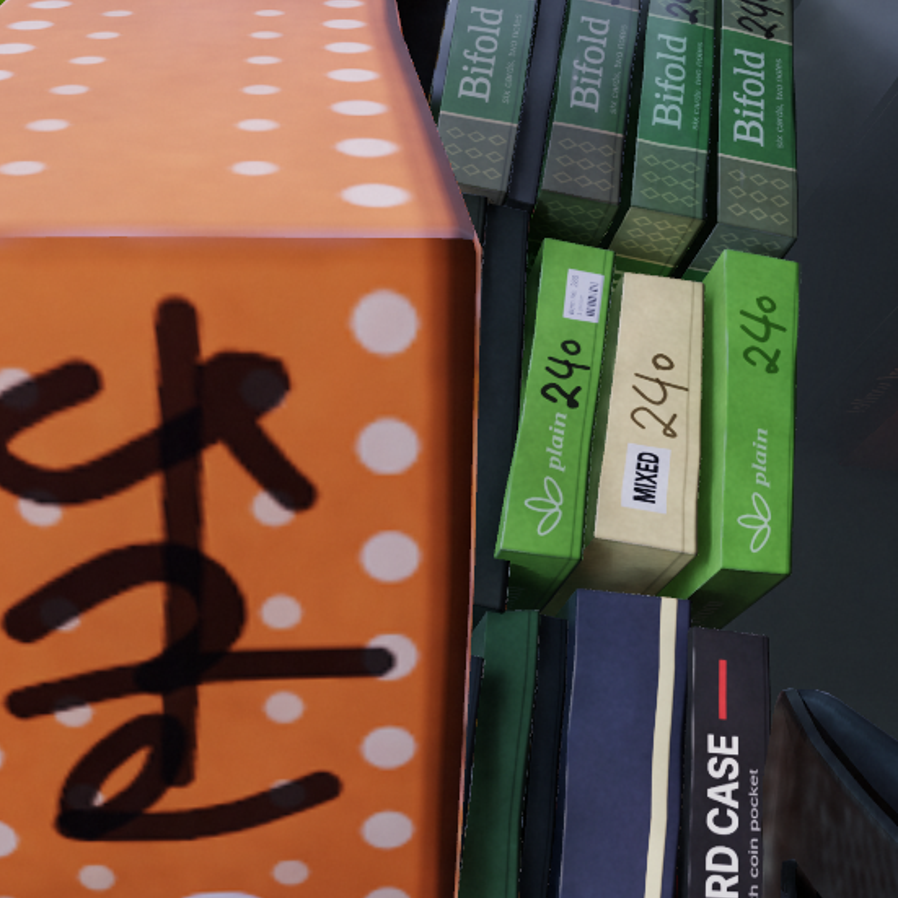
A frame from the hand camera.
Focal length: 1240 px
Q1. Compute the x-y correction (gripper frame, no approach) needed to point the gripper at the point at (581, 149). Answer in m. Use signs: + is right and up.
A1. 0.08, -0.05

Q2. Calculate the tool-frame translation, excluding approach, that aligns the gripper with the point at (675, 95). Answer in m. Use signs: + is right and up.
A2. 0.11, -0.05

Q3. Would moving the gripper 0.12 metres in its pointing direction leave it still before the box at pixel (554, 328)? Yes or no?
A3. yes

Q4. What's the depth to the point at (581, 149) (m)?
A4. 0.42

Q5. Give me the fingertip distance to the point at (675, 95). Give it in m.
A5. 0.39

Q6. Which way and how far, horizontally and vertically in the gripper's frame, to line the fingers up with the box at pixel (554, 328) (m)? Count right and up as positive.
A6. 0.06, -0.10

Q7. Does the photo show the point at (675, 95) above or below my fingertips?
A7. above

